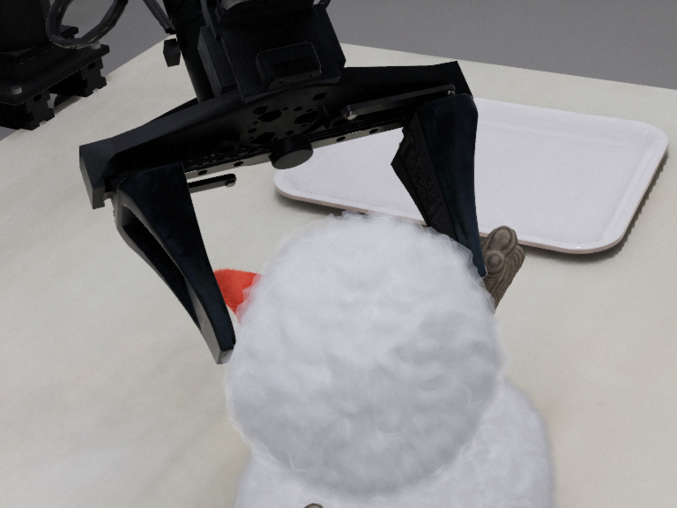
Of the two, the surface at (86, 414) and the surface at (262, 131), which is closest to the camera? -> the surface at (262, 131)
How far does the surface at (273, 46) lie from the point of view of this shot? -> 43.4 centimetres
Is the surface at (629, 268) in front of the surface at (94, 106), as seen from the camera? (yes/no) -> yes
